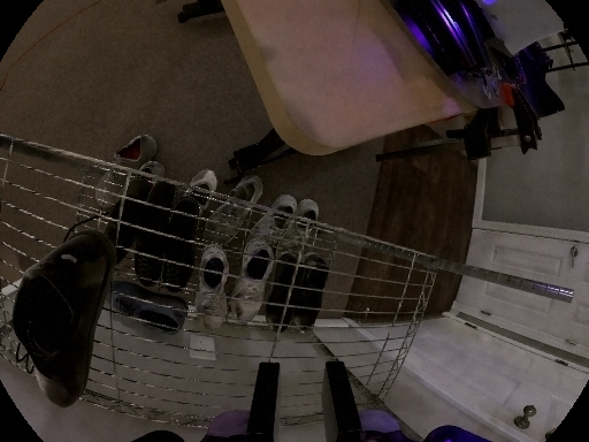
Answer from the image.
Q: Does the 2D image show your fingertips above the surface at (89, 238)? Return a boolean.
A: False
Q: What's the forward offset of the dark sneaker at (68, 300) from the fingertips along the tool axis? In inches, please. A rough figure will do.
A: 2
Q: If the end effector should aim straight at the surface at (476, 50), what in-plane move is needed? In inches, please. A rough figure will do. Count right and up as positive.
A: 7, 9
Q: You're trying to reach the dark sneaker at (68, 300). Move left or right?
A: left
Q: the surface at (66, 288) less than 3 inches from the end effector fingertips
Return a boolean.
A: False
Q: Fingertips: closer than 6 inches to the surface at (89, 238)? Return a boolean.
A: False
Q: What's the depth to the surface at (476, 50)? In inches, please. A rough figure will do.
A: 5
